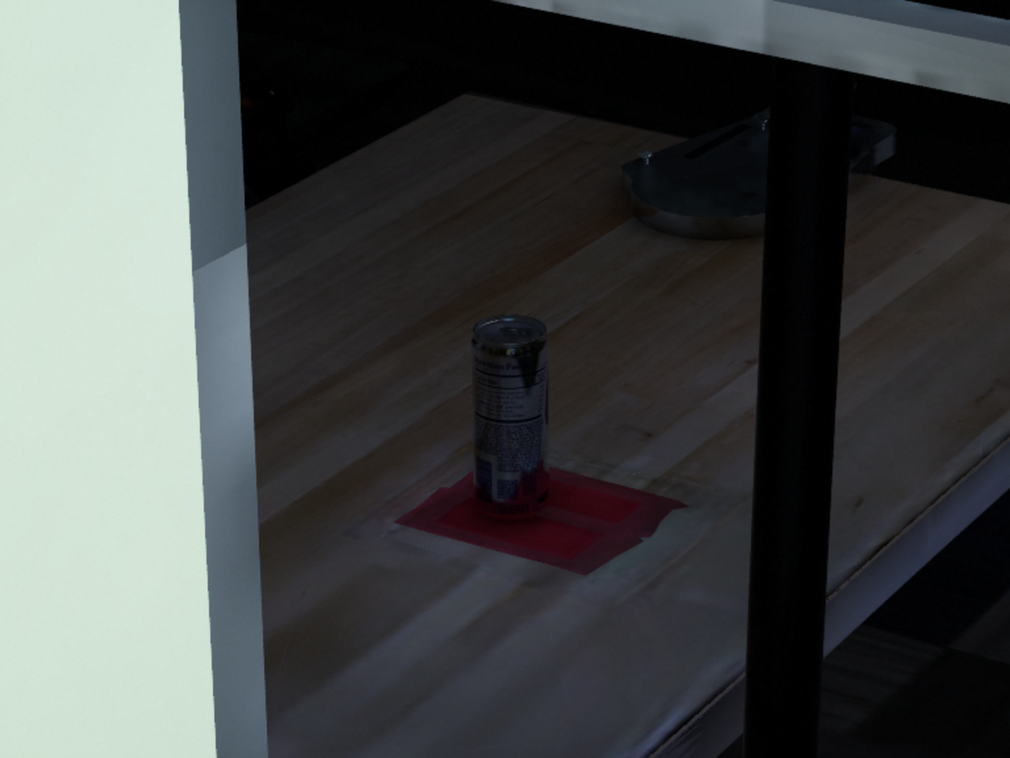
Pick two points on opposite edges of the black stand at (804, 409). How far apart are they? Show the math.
Real span ~ 3.5 cm
Edges: (756, 407), (834, 411)
Span in the image = sqrt((834 - 756)**2 + (411 - 407)**2) = 78 px
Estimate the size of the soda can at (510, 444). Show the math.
Real span ~ 14.2 cm
Edges: (509, 314), (512, 519)
Span in the image = sqrt((512 - 509)**2 + (519 - 314)**2) = 205 px
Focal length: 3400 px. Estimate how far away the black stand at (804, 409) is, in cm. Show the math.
Depth = focal length * real span / span in the image = 3400 * 3.5 / 78 = 152.6 cm
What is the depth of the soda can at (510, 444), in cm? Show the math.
Depth = focal length * real span / span in the image = 3400 * 14.2 / 205 = 235.5 cm
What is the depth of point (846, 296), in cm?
272.7
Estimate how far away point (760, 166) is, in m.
2.93
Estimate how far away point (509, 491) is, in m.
2.35
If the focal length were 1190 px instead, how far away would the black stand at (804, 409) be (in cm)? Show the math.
Depth = focal length * real span / span in the image = 1190 * 3.5 / 78 = 53.4 cm
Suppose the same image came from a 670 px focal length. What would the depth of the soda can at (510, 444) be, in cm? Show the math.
Depth = focal length * real span / span in the image = 670 * 14.2 / 205 = 46.4 cm
